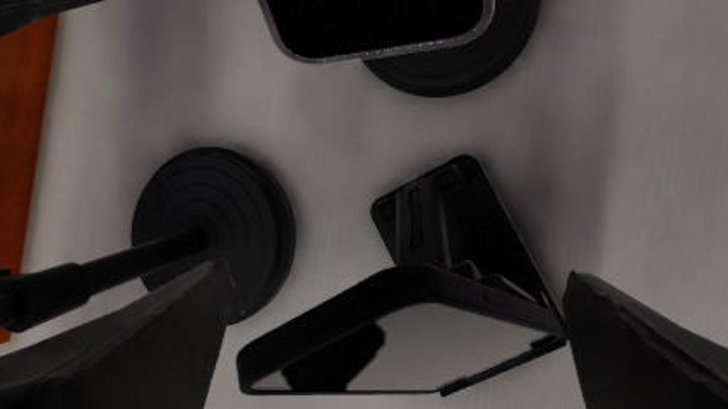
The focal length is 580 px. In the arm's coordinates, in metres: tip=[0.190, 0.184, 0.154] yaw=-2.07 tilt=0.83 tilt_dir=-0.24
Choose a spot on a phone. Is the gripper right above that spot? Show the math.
Phone: at (453, 337)
Going straight down, the gripper lands at: (484, 204)
Error right in the image ≈ 0.004 m
Error up in the image ≈ -0.040 m
Image right, in the arm's axes = (cos(yaw), sin(yaw)) = (cos(-2.07), sin(-2.07)) = (-0.479, -0.878)
Image up, in the arm's axes = (-sin(yaw), cos(yaw)) = (0.878, -0.479)
Move = error right · image right + error up · image up = 0.004 · (-0.479, -0.878) + (-0.040) · (0.878, -0.479) = (-0.037, 0.016) m
New position = tip + move = (0.190, 0.184) + (-0.037, 0.016) = (0.153, 0.200) m
Distance to move = √((-0.037)² + 0.016²) = 0.040 m
Lined up (within 0.02 m)? 0.040 ≥ 0.02, so no
